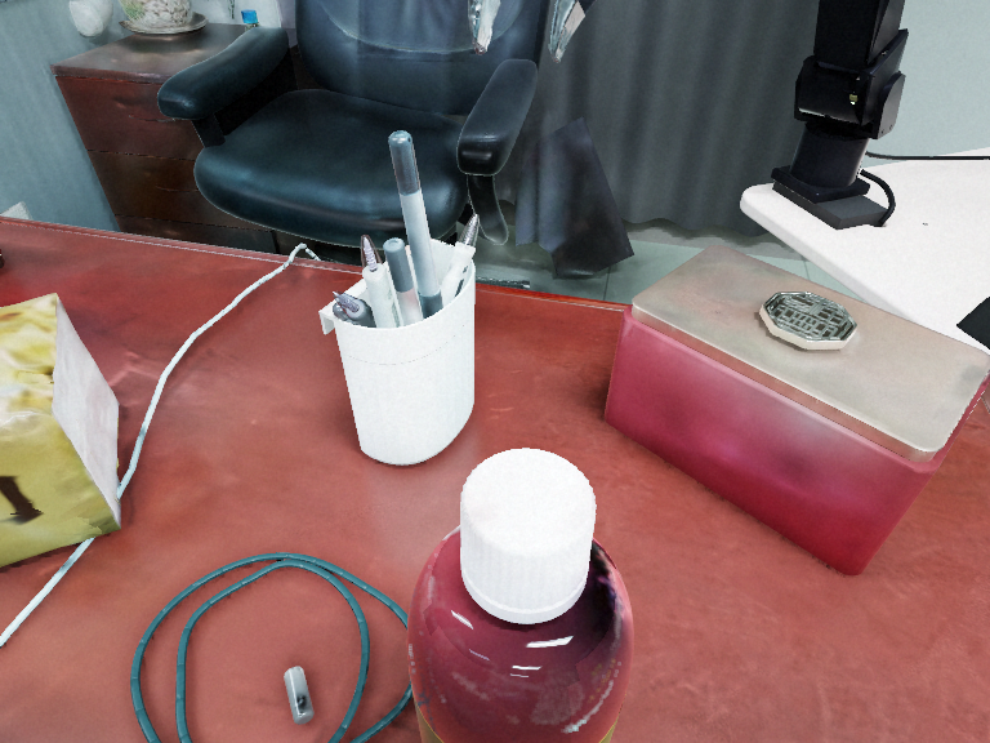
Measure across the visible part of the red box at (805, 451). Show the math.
Real size ~ 16.4 cm
Edge pixels: (604, 415), (933, 475)
Size in pixels = sqrt((933 - 604)**2 + (475 - 415)**2) = 334 px
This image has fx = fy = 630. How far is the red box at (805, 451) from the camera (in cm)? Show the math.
Depth = focal length * real size / size in pixels = 630 * 16.4 / 334 = 30.9 cm
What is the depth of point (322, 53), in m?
1.415
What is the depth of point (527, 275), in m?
1.795
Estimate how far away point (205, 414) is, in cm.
38.3
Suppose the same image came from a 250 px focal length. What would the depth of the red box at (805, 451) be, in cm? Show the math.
Depth = focal length * real size / size in pixels = 250 * 16.4 / 334 = 12.3 cm
